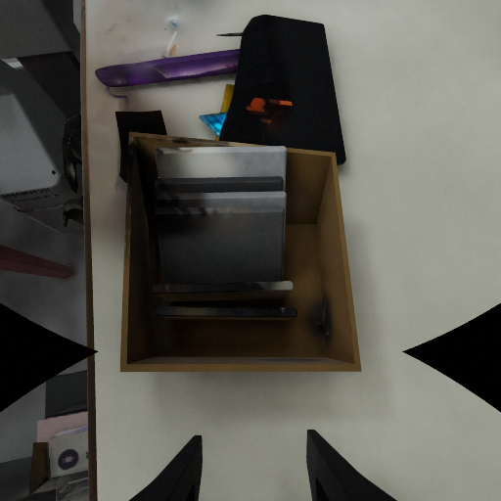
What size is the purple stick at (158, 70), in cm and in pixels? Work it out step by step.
Physical size ≈ 11.4 cm
Edges: (97, 78), (237, 60)
Size in the image = √((237 - 97)² + (78 - 60)²) = 141 px
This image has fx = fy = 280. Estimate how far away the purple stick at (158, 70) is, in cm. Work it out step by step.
Distance = focal length · physical size / size in the image = 280 · 11.4 / 141 = 22.6 cm
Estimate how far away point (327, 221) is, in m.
0.172
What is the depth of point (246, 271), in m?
0.175
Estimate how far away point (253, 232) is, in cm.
16.4
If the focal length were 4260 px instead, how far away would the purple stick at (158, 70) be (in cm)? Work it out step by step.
Distance = focal length · physical size / size in the image = 4260 · 11.4 / 141 = 344.4 cm
